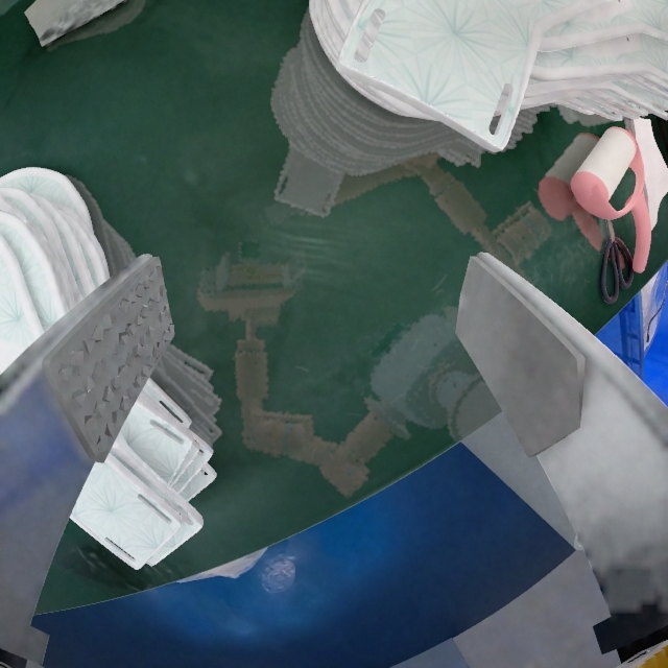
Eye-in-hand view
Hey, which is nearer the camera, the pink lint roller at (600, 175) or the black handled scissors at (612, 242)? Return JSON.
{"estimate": "pink lint roller"}
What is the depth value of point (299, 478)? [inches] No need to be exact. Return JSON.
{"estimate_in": 11}
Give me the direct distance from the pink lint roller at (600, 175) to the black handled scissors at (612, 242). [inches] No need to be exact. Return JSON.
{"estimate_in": 4}
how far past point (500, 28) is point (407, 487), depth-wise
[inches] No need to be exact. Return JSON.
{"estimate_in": 47}
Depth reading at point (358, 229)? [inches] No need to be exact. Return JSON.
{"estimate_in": 10}
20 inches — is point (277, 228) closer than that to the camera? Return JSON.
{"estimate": true}
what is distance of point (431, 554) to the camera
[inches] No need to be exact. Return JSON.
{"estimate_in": 57}
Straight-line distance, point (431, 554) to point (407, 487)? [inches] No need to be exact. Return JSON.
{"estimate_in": 21}
